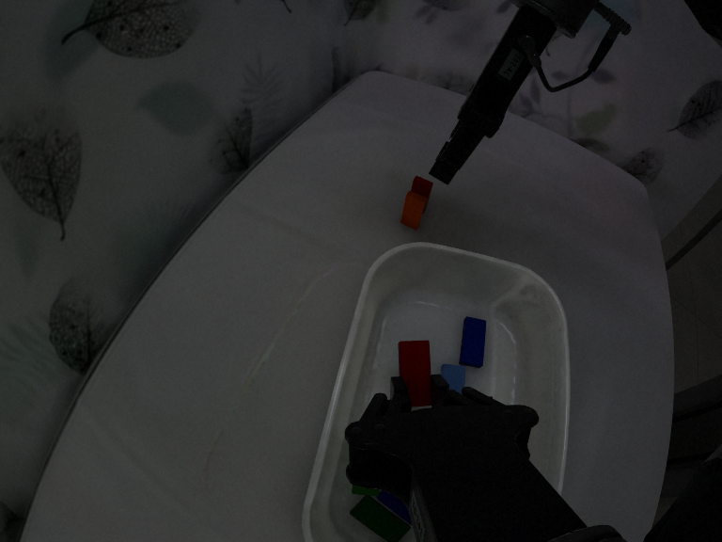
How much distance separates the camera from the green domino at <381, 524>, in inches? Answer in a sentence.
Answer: The distance between the camera and the green domino at <381, 524> comes out to 6.9 inches.
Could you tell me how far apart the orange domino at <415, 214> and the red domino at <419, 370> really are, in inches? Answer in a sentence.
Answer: The red domino at <419, 370> lies at a distance from the orange domino at <415, 214> of about 6.6 inches.
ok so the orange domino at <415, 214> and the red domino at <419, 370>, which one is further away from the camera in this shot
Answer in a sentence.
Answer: Out of the orange domino at <415, 214> and the red domino at <419, 370>, the one further from the camera is the orange domino.
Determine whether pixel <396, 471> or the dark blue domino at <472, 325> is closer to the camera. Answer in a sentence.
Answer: Between the dark blue domino at <472, 325> and pixel <396, 471>, the nearer to the camera turns out to be pixel <396, 471>.
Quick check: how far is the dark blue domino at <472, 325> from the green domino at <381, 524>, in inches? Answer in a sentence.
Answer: A straight line from the dark blue domino at <472, 325> to the green domino at <381, 524> would be 7.0 inches long.
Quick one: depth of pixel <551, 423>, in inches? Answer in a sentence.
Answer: Seen from the camera, pixel <551, 423> lies at a depth of 7.1 inches.
